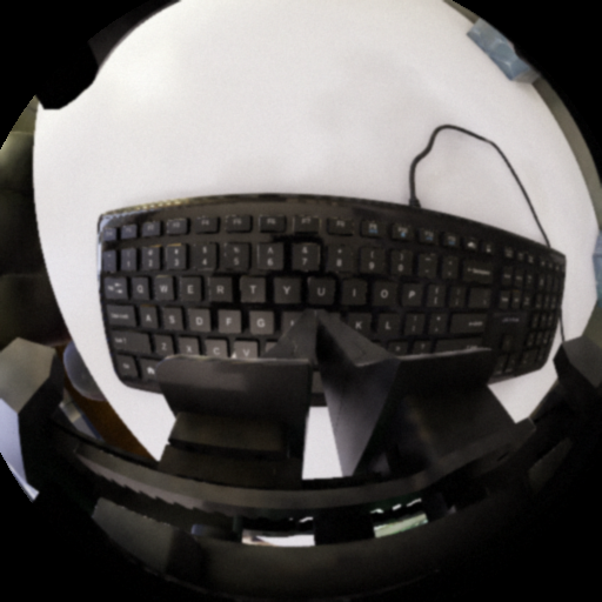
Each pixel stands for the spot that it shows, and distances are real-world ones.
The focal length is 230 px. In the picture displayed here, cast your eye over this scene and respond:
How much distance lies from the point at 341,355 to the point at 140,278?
0.13 meters

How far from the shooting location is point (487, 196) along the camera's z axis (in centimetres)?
14.7

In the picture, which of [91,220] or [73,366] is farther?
[73,366]

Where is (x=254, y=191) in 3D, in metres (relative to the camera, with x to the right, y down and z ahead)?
(-0.031, -0.074, 0.142)

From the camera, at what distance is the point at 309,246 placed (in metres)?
0.12

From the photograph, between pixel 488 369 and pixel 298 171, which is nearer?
pixel 488 369

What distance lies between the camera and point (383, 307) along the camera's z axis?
13.4cm

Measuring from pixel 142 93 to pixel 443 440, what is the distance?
30.6 cm

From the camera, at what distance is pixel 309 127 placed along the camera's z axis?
138 millimetres

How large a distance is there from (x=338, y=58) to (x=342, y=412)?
269mm

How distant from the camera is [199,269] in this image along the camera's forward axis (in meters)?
0.13

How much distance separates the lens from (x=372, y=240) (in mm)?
126

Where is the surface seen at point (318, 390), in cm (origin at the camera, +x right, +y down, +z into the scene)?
(1.1, 5.8, 14.2)

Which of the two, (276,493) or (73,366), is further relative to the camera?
(73,366)

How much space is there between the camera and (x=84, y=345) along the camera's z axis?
147 millimetres

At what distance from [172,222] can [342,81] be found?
18.0 cm

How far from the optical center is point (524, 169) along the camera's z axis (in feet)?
0.47
